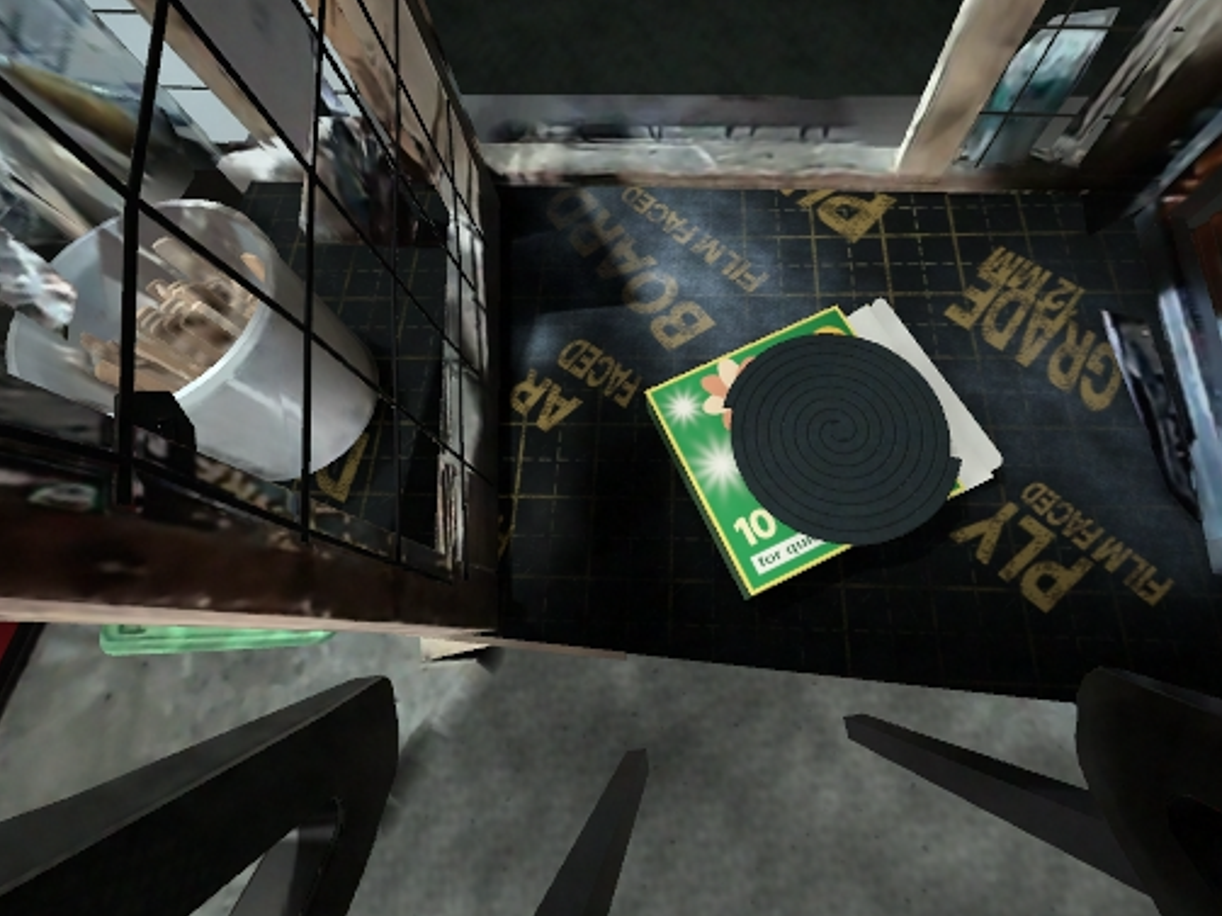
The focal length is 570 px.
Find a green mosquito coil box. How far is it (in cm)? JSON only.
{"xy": [776, 555], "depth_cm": 31.0}
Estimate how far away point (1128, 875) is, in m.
0.436
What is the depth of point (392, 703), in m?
0.076
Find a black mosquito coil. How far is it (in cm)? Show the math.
Pixel: (810, 411)
Opposite edges: (804, 335), (876, 543)
Size in pixels = sqrt((876 - 804)**2 + (543 - 335)**2) = 220 px
Real size ~ 13.0 cm
Depth = focal length * real size / size in pixels = 570 * 13.0 / 220 = 33.7 cm
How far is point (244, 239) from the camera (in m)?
0.328
